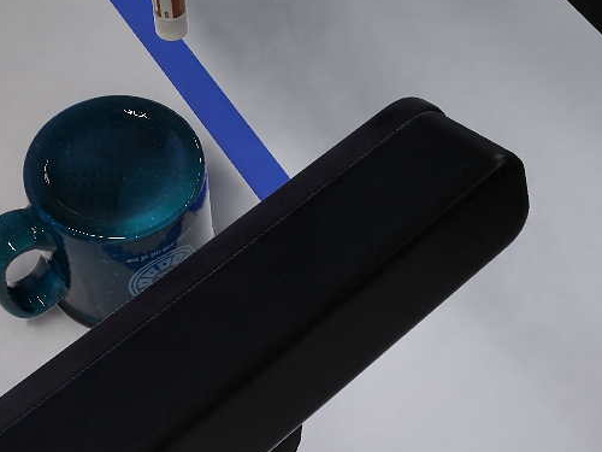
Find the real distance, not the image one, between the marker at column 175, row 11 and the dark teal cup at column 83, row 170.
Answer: 9.5 cm
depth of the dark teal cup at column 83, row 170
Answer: 67.5 cm
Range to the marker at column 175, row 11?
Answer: 66.1 cm
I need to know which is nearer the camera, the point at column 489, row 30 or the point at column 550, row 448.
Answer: the point at column 550, row 448
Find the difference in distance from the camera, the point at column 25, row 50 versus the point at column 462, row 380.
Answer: 12.7 cm
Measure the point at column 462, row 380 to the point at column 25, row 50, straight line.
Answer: 35.7 cm
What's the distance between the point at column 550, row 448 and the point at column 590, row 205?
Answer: 16.3 cm
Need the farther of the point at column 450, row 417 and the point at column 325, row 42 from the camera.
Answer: the point at column 325, row 42
